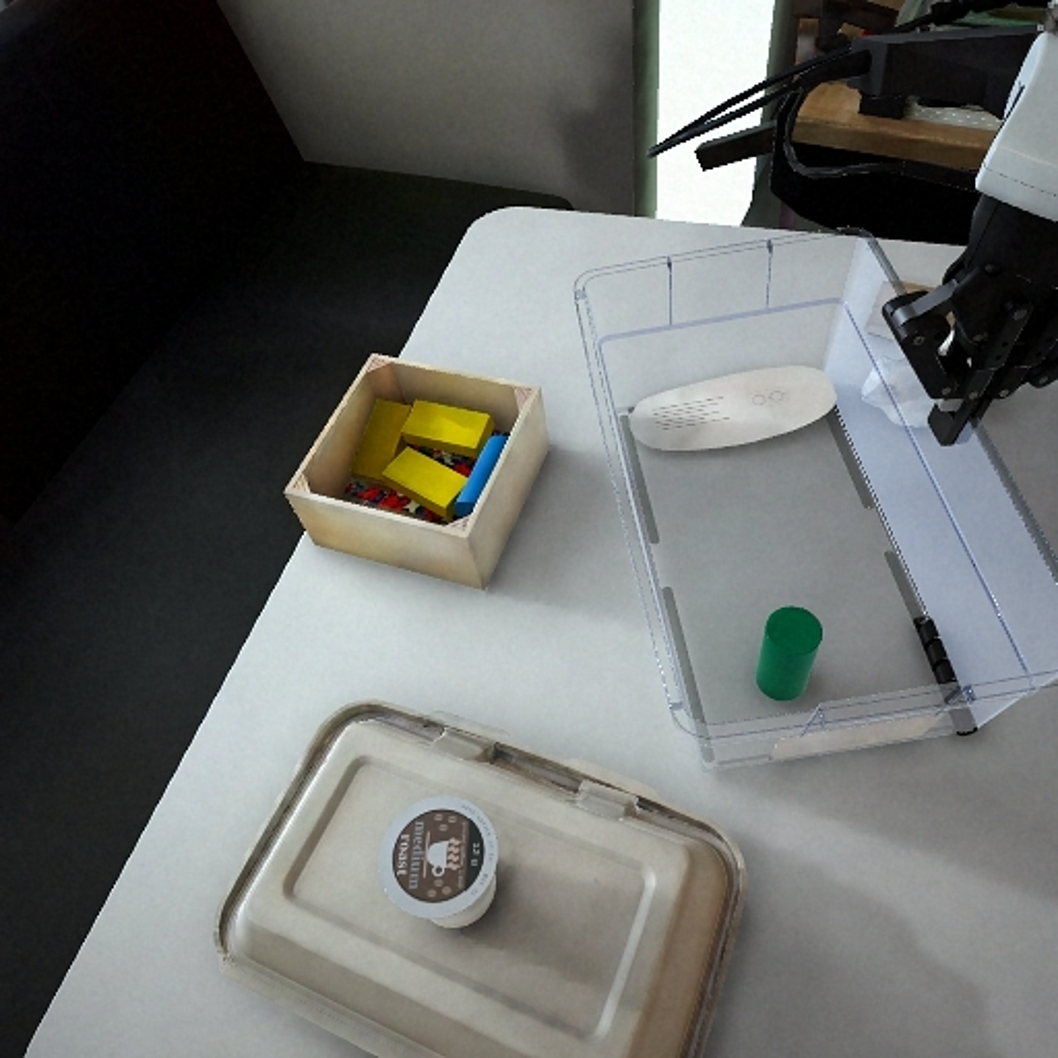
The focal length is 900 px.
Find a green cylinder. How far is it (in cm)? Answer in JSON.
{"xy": [792, 664], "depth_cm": 48.4}
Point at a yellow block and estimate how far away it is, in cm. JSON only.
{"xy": [375, 457], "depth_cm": 64.7}
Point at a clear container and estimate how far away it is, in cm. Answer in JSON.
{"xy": [701, 546], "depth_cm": 59.0}
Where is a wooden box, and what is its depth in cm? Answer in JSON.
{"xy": [368, 532], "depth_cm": 58.6}
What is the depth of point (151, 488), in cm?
103.8
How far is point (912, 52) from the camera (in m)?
0.39
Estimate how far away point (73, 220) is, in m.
1.06
